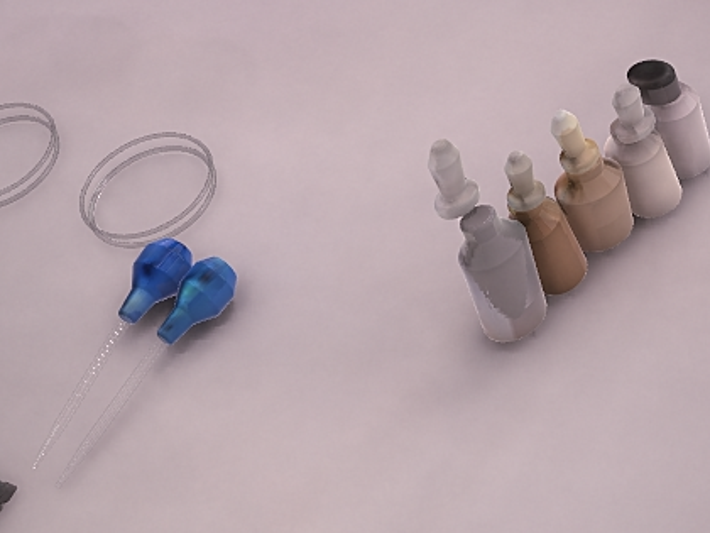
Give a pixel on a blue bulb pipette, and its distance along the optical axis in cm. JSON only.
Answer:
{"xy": [163, 263], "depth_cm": 119.6}

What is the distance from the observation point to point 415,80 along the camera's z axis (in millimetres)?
1281

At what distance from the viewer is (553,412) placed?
1.077 meters

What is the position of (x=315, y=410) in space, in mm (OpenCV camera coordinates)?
(-21, 77, 1128)

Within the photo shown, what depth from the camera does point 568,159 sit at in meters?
1.091

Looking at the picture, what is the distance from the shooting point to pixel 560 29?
1.271 meters

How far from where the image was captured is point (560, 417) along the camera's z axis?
1.074 m

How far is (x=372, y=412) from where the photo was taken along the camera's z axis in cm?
111.4

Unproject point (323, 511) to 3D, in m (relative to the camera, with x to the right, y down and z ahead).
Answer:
(-0.016, 0.125, 1.079)

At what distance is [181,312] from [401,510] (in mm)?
191

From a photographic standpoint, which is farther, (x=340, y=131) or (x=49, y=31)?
(x=49, y=31)

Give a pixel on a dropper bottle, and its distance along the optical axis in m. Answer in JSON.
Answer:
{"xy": [649, 154], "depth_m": 1.114}

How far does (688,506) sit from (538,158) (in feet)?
0.870

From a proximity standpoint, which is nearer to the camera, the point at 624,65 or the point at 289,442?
the point at 289,442

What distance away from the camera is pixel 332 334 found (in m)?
1.161

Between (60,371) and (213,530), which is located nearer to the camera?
(213,530)

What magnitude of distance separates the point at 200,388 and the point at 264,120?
0.685 feet

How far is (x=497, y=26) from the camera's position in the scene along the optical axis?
1291 millimetres

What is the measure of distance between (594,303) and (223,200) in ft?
0.843
